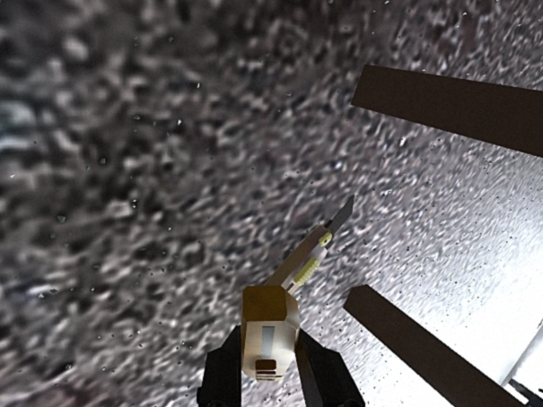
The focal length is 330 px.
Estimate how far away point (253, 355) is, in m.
0.149
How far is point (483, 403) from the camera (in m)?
0.263
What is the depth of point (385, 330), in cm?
33.1
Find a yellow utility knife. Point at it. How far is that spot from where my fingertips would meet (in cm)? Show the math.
Where the fingertips would meet: at (266, 332), depth ≈ 15.7 cm
Yellow utility knife: at (265, 336), depth ≈ 12.7 cm
Ahead = object depth - fingertip depth = 12.7 - 15.7 = -3.0 cm
Right of the fingertips ≈ -0.3 cm
Down from the fingertips ≈ -1.0 cm
Straight-line distance = sqrt(ahead^2 + right^2 + down^2) = sqrt((-3.0)^2 + (-0.3)^2 + (-1.0)^2) = 3.2 cm
